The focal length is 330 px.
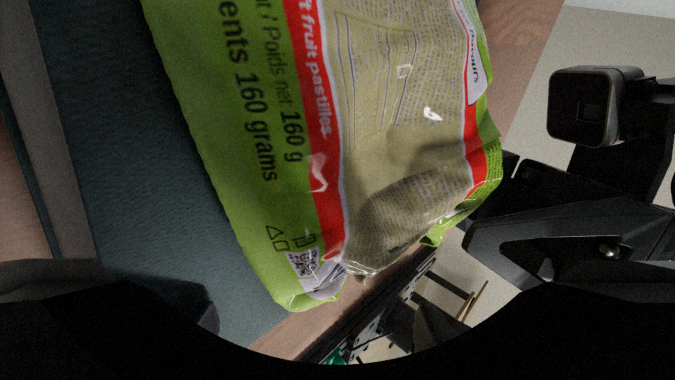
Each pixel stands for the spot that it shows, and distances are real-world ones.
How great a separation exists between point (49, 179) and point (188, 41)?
0.08 m

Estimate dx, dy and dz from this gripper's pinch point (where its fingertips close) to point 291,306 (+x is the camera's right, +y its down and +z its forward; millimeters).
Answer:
(-11, 5, 22)

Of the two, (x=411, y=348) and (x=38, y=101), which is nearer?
(x=38, y=101)

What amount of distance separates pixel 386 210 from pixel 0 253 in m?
0.15

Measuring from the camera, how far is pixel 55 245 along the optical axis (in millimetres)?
145

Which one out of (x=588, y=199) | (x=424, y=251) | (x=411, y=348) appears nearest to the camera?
(x=588, y=199)

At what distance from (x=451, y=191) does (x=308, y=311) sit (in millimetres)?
294

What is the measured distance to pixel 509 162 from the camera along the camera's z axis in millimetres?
228

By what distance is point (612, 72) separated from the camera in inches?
6.57

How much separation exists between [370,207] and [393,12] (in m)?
0.06

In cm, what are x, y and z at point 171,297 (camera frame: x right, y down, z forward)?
(-5.3, 3.4, 10.4)

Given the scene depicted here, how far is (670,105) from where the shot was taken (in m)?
0.15

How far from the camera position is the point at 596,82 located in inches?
6.81

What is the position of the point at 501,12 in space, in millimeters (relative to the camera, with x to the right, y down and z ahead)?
(225, -242, 452)

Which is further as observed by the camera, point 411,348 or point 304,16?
point 411,348

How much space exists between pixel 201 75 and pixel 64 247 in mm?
114

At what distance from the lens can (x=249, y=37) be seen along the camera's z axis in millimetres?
70

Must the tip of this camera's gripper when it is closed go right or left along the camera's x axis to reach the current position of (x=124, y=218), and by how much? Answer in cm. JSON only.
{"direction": "left", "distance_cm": 4.5}

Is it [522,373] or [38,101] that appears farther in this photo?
[38,101]

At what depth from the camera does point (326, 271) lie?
0.11 m

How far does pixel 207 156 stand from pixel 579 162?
0.23m

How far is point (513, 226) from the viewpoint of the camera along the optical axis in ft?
0.49

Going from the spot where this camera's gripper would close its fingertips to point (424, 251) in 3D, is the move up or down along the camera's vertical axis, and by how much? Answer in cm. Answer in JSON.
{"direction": "down", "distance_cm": 7.9}

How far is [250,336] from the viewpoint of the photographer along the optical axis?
15.2cm

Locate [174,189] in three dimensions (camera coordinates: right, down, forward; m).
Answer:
(-0.044, 0.000, 0.089)

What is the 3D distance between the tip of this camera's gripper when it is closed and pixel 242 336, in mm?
52

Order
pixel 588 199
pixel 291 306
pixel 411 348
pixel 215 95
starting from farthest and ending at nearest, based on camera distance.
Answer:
pixel 411 348
pixel 588 199
pixel 291 306
pixel 215 95
